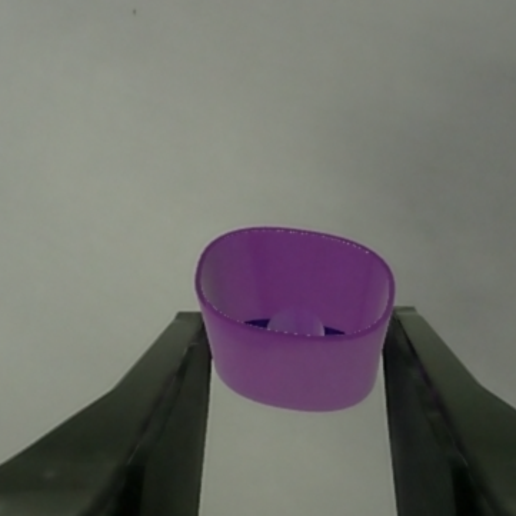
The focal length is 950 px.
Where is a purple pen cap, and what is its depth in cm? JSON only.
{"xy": [303, 305], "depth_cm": 14.9}
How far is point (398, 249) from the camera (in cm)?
20.8
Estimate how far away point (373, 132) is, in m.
0.207
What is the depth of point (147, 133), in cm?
24.9
